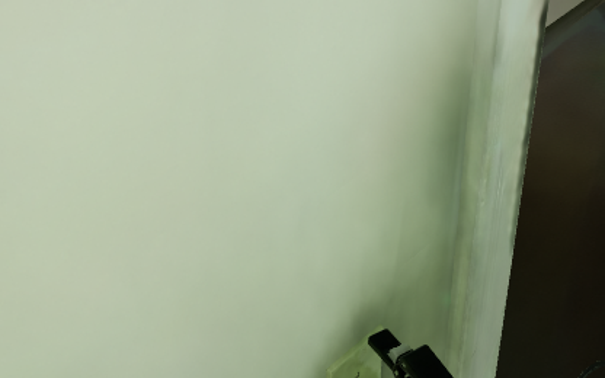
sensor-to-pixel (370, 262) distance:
114.8 cm
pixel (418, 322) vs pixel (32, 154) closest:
pixel (32, 154)
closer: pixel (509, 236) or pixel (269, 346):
pixel (269, 346)
